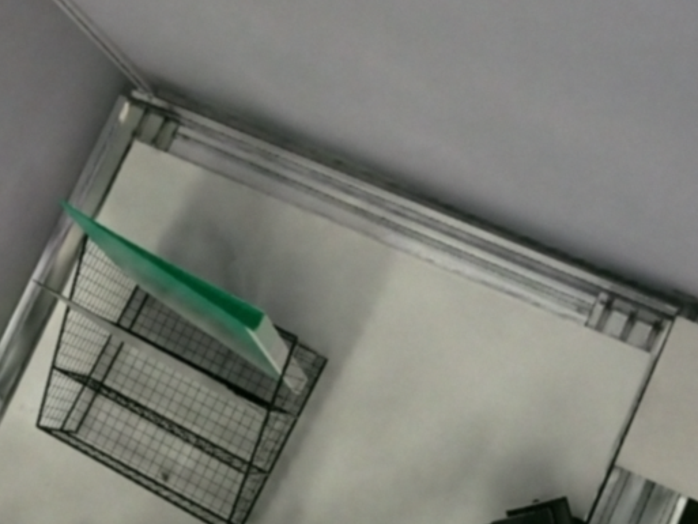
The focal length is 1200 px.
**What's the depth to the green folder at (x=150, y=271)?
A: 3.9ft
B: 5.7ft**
A

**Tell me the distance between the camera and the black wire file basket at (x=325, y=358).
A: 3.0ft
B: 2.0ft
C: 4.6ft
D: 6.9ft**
C

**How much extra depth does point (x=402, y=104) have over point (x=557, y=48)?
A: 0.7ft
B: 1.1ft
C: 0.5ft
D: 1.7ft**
B

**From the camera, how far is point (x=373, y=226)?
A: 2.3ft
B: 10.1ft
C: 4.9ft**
C

